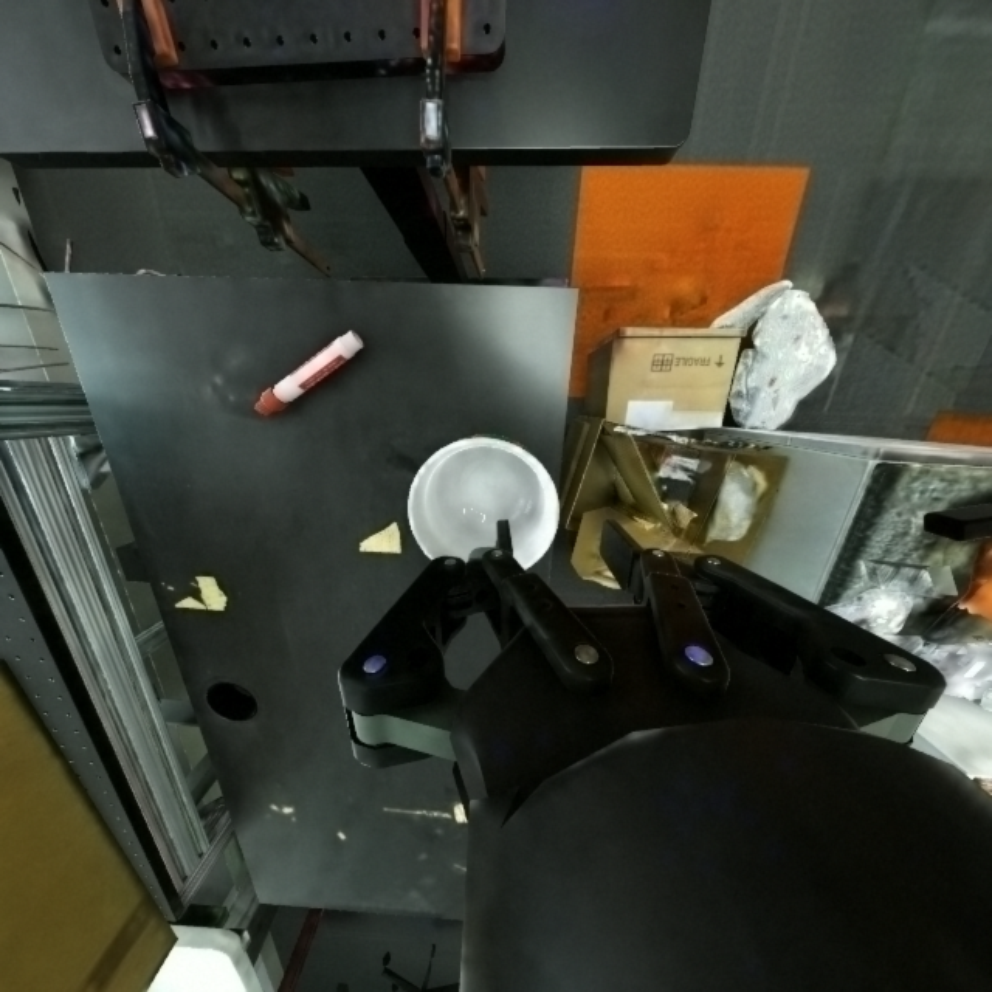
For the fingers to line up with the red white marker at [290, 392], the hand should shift 22.8cm left.
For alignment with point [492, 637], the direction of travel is left.
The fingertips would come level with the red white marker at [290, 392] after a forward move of 14.8cm.
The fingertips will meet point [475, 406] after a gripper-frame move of 5.3cm left, 6.4cm up and 15.8cm forward.
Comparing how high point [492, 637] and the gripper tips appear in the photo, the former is lower.
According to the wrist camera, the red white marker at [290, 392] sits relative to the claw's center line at 7.7cm up.
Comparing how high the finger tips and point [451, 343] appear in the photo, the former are lower.
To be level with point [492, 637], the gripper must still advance 15.3cm.
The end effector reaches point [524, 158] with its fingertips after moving 0.8cm left, 26.3cm up and 17.2cm forward.
